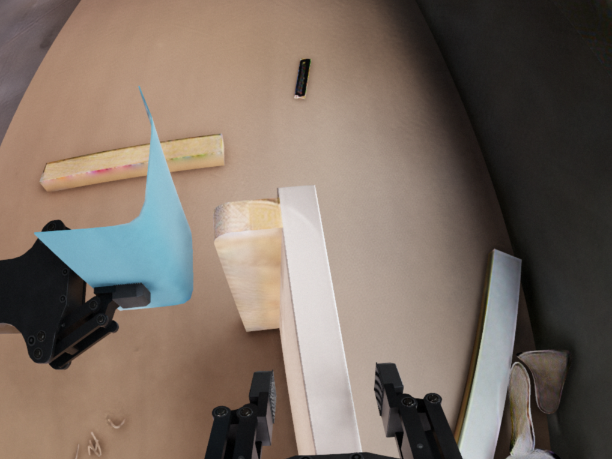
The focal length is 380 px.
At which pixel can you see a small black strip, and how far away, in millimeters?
(301, 86), 579 millimeters

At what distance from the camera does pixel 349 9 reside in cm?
70.9

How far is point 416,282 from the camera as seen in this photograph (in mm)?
447

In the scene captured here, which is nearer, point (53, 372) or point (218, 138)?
point (53, 372)

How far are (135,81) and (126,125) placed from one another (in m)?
0.10

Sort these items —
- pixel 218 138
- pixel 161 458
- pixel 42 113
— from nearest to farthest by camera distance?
pixel 161 458 < pixel 218 138 < pixel 42 113

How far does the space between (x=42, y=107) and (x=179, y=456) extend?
0.59 meters

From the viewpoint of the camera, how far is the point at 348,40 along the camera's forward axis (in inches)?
25.76

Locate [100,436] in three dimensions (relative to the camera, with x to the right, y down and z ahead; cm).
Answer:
(-22.9, 22.2, 33.7)

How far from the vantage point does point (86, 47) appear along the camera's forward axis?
24.35 inches

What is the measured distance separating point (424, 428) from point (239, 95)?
53.9 centimetres

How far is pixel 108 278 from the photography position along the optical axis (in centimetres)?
19.1

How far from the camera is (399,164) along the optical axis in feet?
1.73

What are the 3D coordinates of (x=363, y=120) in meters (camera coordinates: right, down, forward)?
(0.085, -0.165, 0.559)

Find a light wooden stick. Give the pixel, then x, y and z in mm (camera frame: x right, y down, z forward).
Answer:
[69, 174], at (-319, -78, 449)

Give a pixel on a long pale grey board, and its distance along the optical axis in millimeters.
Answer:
[492,342], 398 millimeters

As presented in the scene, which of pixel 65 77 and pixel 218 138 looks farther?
pixel 65 77

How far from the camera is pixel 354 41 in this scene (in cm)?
65.4

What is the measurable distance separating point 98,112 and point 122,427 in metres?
0.46

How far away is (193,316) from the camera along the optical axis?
409mm
